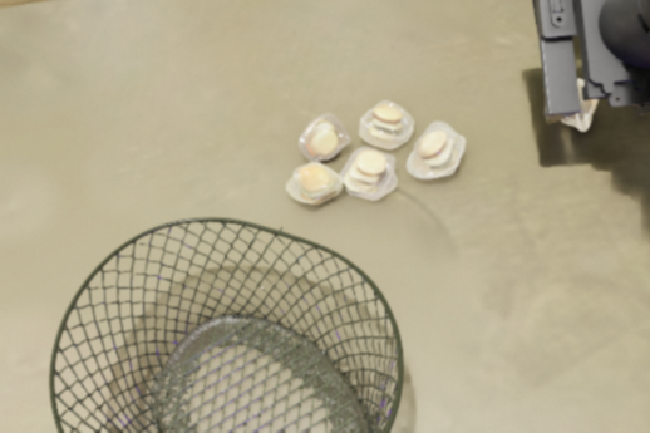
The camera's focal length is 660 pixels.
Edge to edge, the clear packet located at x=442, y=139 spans 3.6 cm.
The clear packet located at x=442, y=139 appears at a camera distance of 50.9 cm.
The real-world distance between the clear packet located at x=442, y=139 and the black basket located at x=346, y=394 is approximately 20.6 cm.
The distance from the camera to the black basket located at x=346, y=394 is 43.6 cm.
